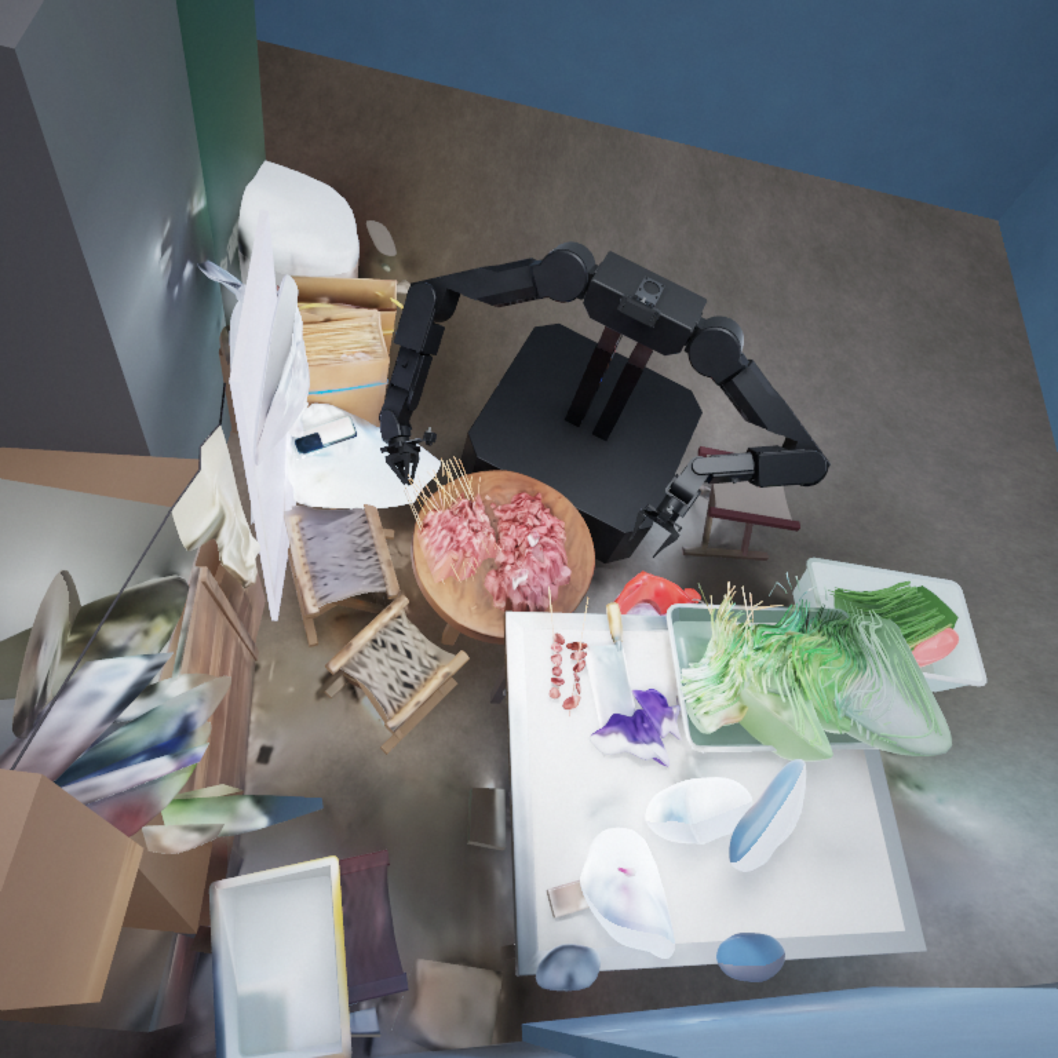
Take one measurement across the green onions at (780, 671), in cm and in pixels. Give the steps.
Physical size ≈ 54.0 cm
Endpoints: (690, 667), (925, 679)
Apparent size = sqrt((925 - 690)^2 + (679 - 667)^2) = 235 px
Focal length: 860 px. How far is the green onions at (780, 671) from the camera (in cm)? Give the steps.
Depth = focal length * physical size / apparent size = 860 * 54.0 / 235 = 197.6 cm
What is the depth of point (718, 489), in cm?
262.9
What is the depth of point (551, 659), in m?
1.962
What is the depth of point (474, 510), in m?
2.228
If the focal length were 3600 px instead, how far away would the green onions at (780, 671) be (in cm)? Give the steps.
Depth = focal length * physical size / apparent size = 3600 * 54.0 / 235 = 827.2 cm
